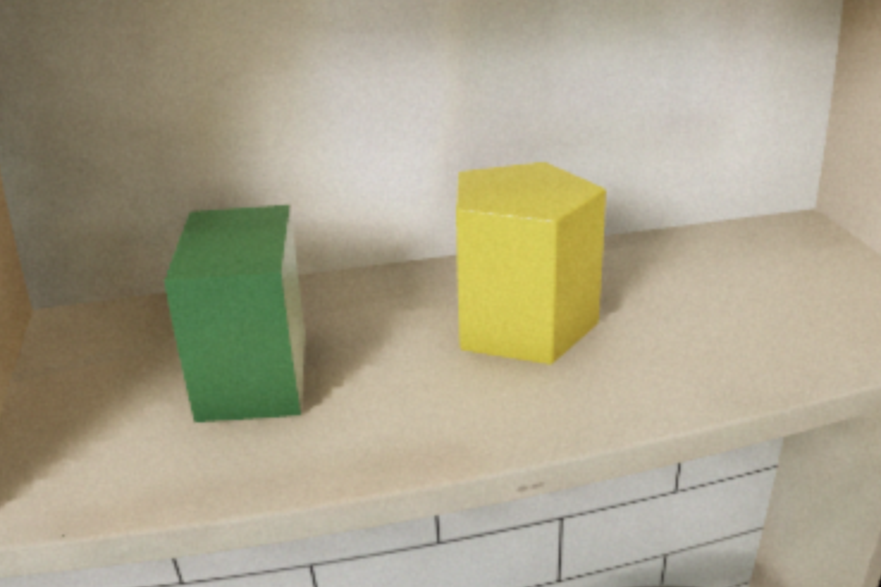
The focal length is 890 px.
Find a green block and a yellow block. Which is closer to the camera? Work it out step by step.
Green block: pixel (232, 277), depth ≈ 17.9 cm
Yellow block: pixel (509, 254), depth ≈ 21.1 cm
Comparison: 17.9 < 21.1
Answer: green block
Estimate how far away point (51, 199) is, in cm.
22.2
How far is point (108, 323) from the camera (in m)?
0.229
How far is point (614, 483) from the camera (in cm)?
33.7
